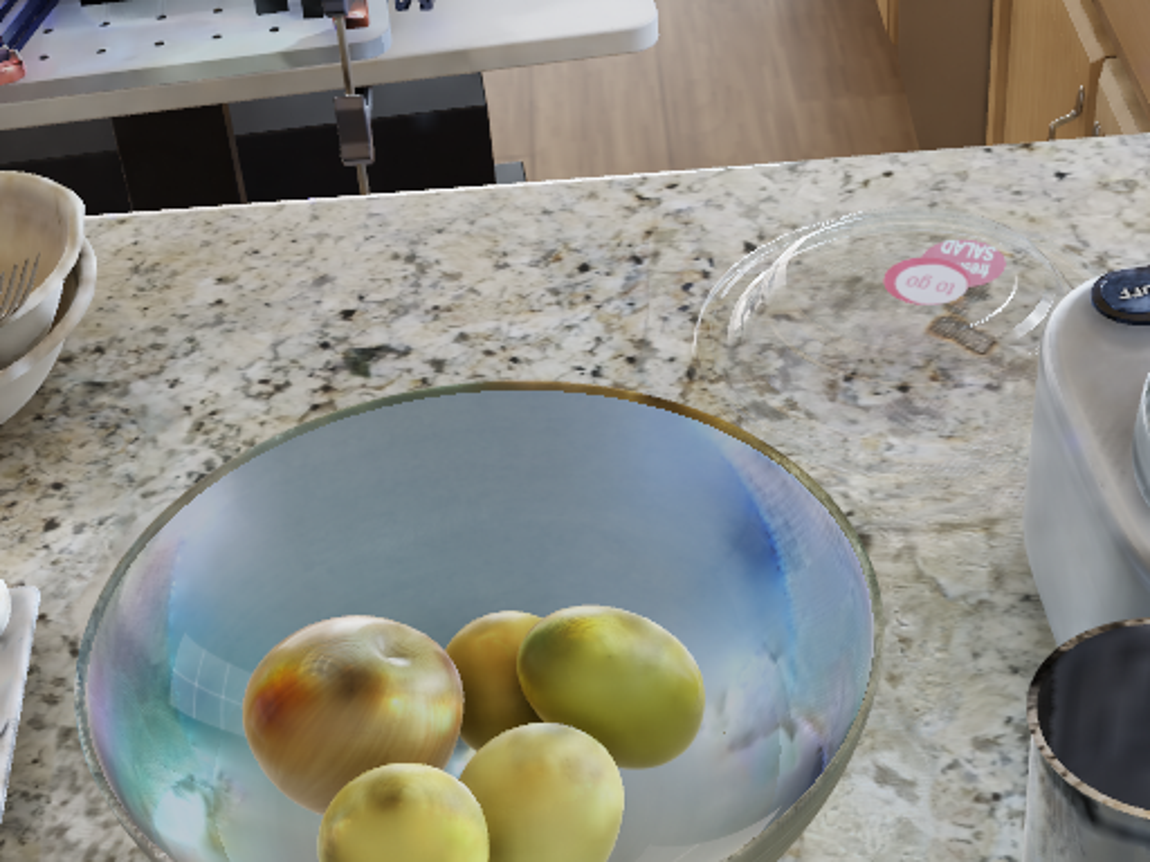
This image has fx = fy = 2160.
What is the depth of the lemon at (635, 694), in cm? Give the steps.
True size ≈ 7.6 cm
Opposite edges: (530, 630), (698, 732)
Size in pixels = sqrt((698 - 530)^2 + (732 - 630)^2) = 197 px
Distance = focal length * true size / size in pixels = 2160 * 7.6 / 197 = 83.3 cm
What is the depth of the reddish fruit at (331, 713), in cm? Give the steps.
True size ≈ 8.2 cm
Opposite edges: (249, 744), (455, 667)
Size in pixels = sqrt((455 - 249)^2 + (744 - 667)^2) = 220 px
Distance = focal length * true size / size in pixels = 2160 * 8.2 / 220 = 80.5 cm
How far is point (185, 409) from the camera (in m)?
1.077
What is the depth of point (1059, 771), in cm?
66.5
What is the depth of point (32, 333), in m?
1.034
